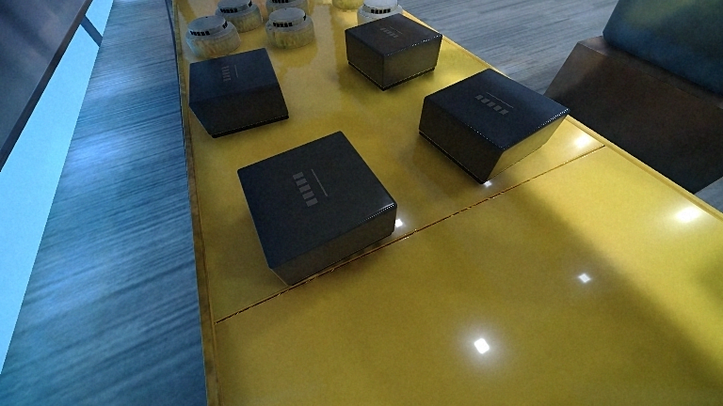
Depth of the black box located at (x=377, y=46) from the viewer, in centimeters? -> 36.3 centimetres
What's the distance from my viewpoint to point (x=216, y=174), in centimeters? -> 30.8 centimetres
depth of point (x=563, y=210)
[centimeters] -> 26.0 centimetres
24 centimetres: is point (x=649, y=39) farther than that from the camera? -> yes
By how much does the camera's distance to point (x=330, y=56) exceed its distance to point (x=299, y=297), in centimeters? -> 24.8 centimetres
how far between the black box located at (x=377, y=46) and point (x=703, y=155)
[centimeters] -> 60.9 centimetres
